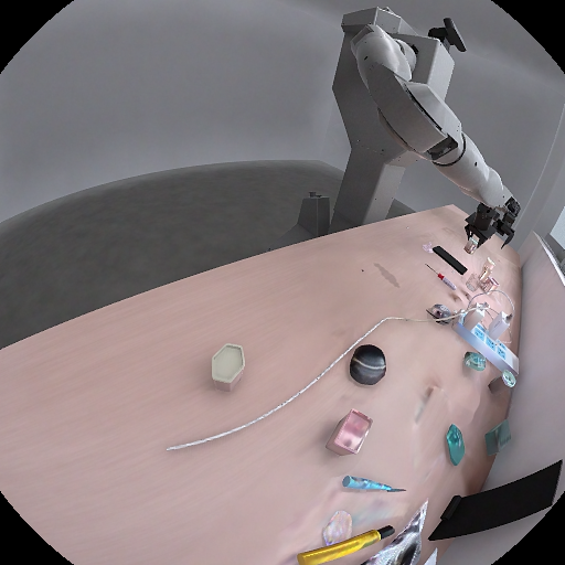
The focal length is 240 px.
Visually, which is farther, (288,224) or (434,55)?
(288,224)

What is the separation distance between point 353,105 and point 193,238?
59.25 inches

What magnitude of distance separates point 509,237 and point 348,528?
1.14m

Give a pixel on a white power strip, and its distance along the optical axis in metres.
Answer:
(509,360), 0.379 metres

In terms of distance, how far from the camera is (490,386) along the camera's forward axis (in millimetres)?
341

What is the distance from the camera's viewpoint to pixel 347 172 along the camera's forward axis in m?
0.83

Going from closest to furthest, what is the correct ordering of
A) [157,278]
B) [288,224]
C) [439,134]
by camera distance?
1. [439,134]
2. [157,278]
3. [288,224]

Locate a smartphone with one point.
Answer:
(438, 249)

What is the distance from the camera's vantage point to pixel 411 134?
0.910ft

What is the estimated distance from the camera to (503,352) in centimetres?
39.6

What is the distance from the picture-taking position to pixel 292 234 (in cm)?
120.2

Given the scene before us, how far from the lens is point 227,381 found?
26.7 cm

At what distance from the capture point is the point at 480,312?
1.320 ft

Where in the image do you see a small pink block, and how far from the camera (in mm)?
(355, 429), 248 mm

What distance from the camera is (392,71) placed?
25.1 centimetres

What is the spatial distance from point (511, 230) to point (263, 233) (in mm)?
1767

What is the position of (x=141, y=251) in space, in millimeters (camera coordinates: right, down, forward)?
(-1056, -236, 1597)

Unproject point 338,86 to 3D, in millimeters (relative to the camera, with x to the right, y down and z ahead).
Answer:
(211, -741, 689)

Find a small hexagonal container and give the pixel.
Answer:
(234, 363)

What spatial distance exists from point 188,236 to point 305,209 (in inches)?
43.18
